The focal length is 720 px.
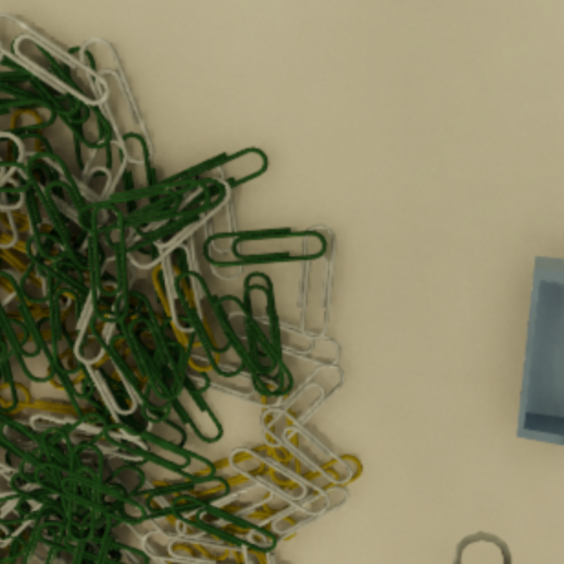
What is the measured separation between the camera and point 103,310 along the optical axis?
182 millimetres

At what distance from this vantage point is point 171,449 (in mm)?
193

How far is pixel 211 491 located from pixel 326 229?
0.078m

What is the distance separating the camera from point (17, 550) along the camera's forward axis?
217mm

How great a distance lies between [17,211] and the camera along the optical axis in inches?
7.22

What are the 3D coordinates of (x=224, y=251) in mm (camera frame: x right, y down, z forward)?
(-12, -8, 176)

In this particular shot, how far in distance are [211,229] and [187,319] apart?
0.075ft

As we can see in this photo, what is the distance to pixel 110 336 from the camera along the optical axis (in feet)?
0.608

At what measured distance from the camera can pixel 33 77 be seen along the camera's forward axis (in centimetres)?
16.9

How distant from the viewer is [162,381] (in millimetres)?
187

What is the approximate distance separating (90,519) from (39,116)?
100 millimetres

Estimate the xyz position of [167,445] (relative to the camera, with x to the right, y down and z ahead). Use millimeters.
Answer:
(-25, 39, 193)

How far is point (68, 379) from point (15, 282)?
2.7 centimetres

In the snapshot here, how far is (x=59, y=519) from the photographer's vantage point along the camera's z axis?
211 mm

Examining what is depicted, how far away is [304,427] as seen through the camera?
18.7 cm

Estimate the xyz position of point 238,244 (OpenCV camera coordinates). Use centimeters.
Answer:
(-0.8, -1.0, 17.4)
